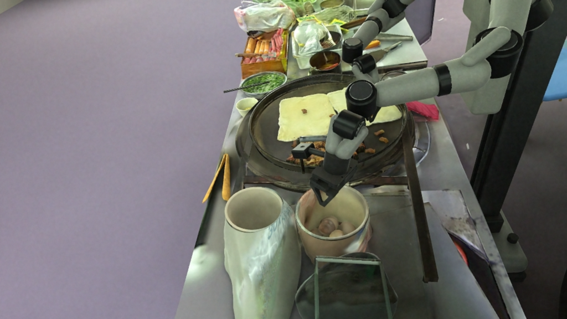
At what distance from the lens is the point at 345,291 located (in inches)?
29.54

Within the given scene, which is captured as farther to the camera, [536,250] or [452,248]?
[536,250]

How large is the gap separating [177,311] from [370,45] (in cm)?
146.8

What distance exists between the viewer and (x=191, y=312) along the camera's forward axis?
926 mm

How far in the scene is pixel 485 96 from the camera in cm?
112.9

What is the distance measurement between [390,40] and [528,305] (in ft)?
4.46

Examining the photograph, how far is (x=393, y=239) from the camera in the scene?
987mm

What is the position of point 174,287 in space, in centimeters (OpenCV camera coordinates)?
(-57.1, 66.9, 186.3)

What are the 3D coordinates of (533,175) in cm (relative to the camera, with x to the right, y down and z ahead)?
(143.4, 9.1, 204.7)

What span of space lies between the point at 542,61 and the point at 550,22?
0.12 meters

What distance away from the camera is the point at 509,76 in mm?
1085

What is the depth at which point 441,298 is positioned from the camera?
848mm

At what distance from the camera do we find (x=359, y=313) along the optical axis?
0.75 meters

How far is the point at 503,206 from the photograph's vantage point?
6.310 feet

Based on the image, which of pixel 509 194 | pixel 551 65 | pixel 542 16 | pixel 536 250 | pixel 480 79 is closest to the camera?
pixel 480 79

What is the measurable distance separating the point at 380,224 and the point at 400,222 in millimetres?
54

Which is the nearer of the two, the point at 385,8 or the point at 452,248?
the point at 452,248
